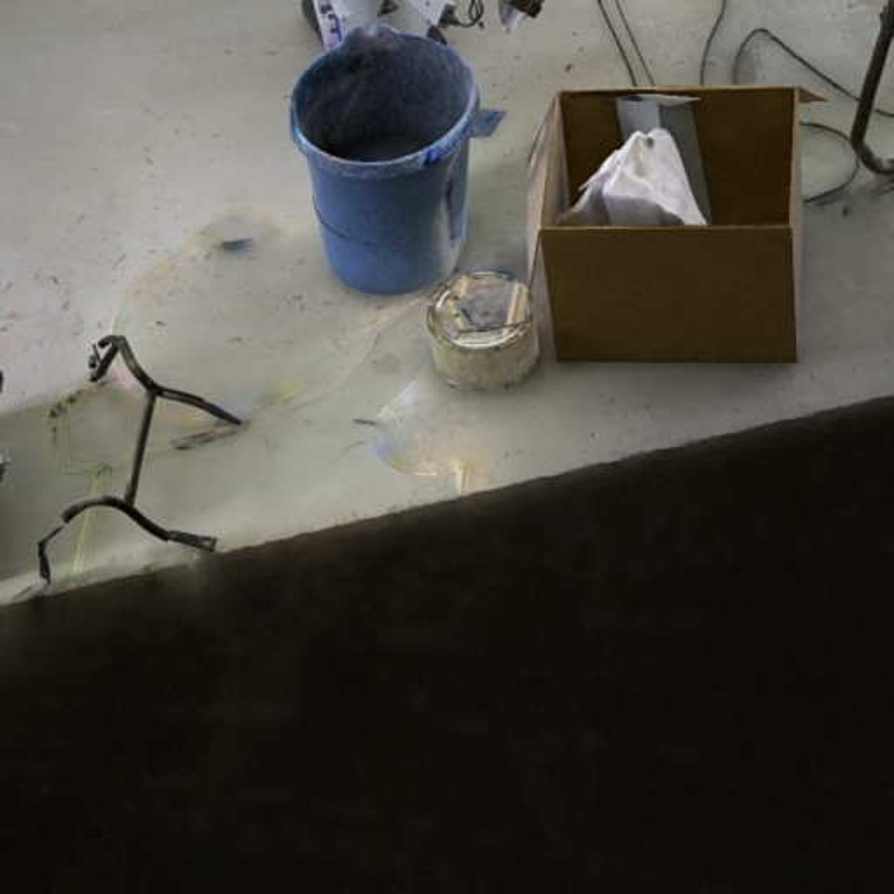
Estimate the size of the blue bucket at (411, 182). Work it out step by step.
Actual span ≈ 39.1 cm
Opposite edges: (363, 293), (394, 28)
Span in pixels = √((394 − 363)² + (293 − 28)²) = 267 px
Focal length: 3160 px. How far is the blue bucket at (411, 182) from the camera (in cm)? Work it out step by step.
Distance from the camera = focal length × actual span ÷ span in pixels = 3160 × 39.1 ÷ 267 = 462.8 cm
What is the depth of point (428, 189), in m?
4.524
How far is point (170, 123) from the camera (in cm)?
498.2
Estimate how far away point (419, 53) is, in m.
4.619
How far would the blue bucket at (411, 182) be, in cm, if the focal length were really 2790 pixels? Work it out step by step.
Distance from the camera = focal length × actual span ÷ span in pixels = 2790 × 39.1 ÷ 267 = 408.6 cm
